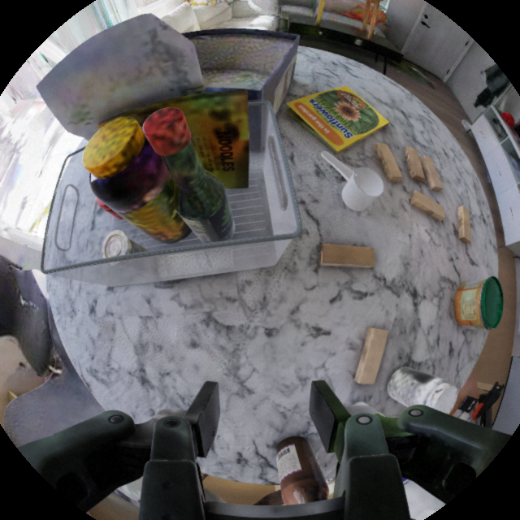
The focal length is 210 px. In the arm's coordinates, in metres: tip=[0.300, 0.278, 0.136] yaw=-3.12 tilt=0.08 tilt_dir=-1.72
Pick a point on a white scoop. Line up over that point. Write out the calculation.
White scoop: pixel (366, 179)
Going straight down, the gripper lands at: (260, 344)
Error right in the image ≈ 0.154 m
Error up in the image ≈ 0.220 m
Image right, in the arm's axes = (cos(yaw), sin(yaw)) = (cos(-3.12), sin(-3.12)) = (-1.000, -0.022)
Image up, in the arm's axes = (-sin(yaw), cos(yaw)) = (0.022, -1.000)
Move = error right · image right + error up · image up = 0.154 · (-1.000, -0.022) + 0.220 · (0.022, -1.000) = (-0.149, -0.223) m
New position = tip + move = (0.300, 0.278) + (-0.149, -0.223) = (0.151, 0.055) m
Length of the move = √((-0.149)² + (-0.223)²) = 0.268 m
Already lined up (within 0.02 m)? 0.268 ≥ 0.02, so no
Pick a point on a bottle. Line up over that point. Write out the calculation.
Bottle: pixel (203, 196)
Going straight down, the gripper lands at: (260, 344)
Error right in the image ≈ -0.046 m
Error up in the image ≈ 0.132 m
Image right, in the arm's axes = (cos(yaw), sin(yaw)) = (cos(-3.12), sin(-3.12)) = (-1.000, -0.022)
Image up, in the arm's axes = (-sin(yaw), cos(yaw)) = (0.022, -1.000)
Move = error right · image right + error up · image up = -0.046 · (-1.000, -0.022) + 0.132 · (0.022, -1.000) = (0.049, -0.131) m
New position = tip + move = (0.300, 0.278) + (0.049, -0.131) = (0.349, 0.147) m
Length of the move = √(0.049² + (-0.131)²) = 0.140 m
Already lined up (within 0.02 m)? 0.140 ≥ 0.02, so no
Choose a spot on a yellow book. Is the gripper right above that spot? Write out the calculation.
Yellow book: pixel (336, 131)
Going straight down, the gripper lands at: (260, 344)
Error right in the image ≈ 0.132 m
Error up in the image ≈ 0.331 m
Image right, in the arm's axes = (cos(yaw), sin(yaw)) = (cos(-3.12), sin(-3.12)) = (-1.000, -0.022)
Image up, in the arm's axes = (-sin(yaw), cos(yaw)) = (0.022, -1.000)
Move = error right · image right + error up · image up = 0.132 · (-1.000, -0.022) + 0.331 · (0.022, -1.000) = (-0.125, -0.334) m
New position = tip + move = (0.300, 0.278) + (-0.125, -0.334) = (0.175, -0.056) m
Length of the move = √((-0.125)² + (-0.334)²) = 0.357 m
Lined up (within 0.02 m)? 0.357 ≥ 0.02, so no
